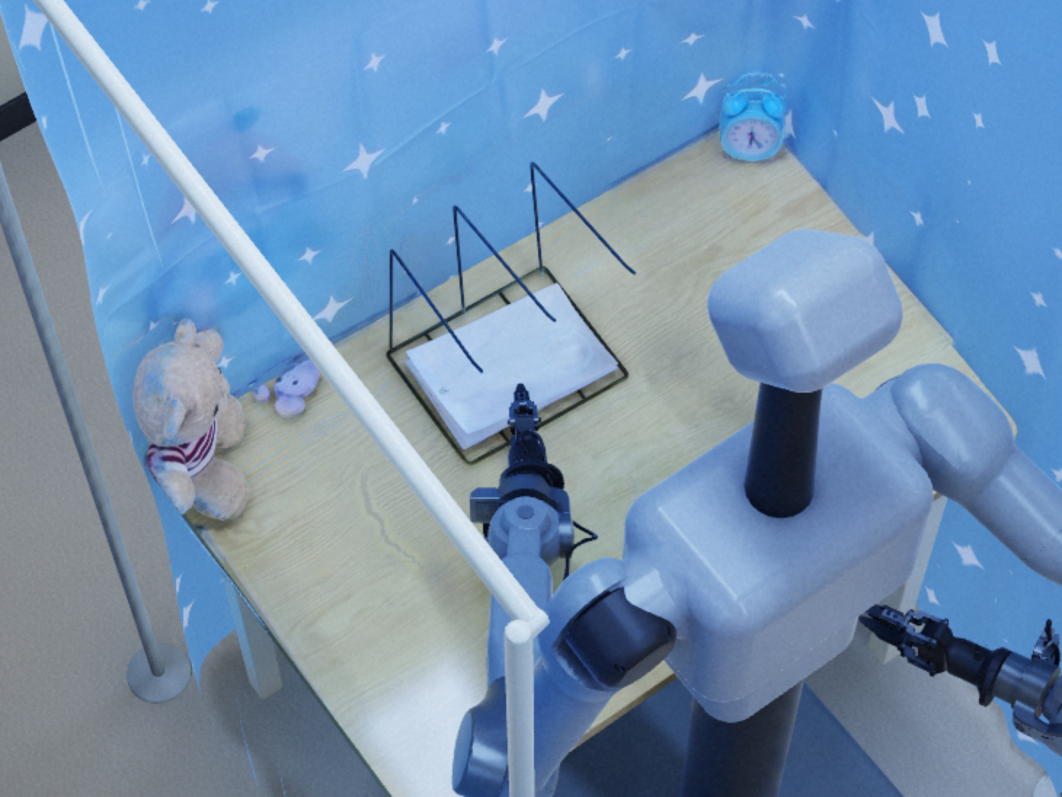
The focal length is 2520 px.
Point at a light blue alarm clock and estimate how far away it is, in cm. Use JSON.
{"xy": [754, 128], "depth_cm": 356.1}
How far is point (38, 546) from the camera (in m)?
4.147
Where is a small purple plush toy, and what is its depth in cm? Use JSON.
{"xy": [303, 373], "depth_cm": 340.8}
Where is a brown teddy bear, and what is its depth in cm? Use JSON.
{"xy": [175, 399], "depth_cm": 310.0}
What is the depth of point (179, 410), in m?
3.090
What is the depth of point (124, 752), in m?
3.971
